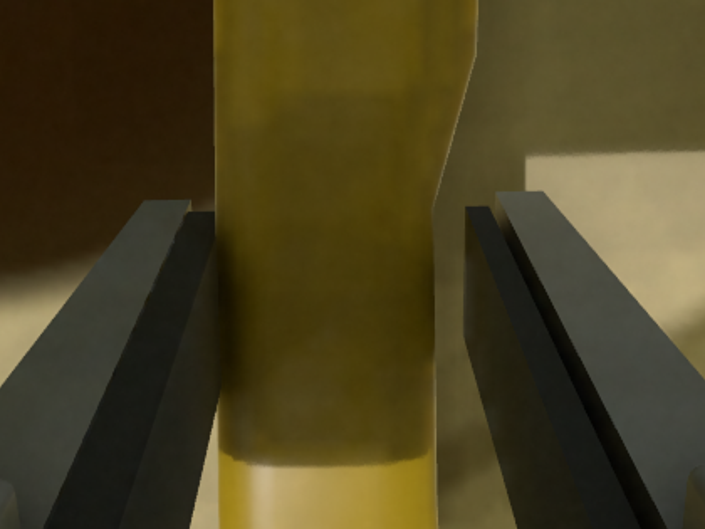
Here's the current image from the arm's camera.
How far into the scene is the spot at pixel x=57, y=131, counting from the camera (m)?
0.13 m
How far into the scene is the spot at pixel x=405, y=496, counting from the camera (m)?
0.08 m
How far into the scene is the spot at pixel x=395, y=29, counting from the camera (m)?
0.07 m
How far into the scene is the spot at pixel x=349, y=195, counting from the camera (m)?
0.07 m
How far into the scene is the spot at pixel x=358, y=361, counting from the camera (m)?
0.07 m
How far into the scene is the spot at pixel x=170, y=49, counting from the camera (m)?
0.12 m
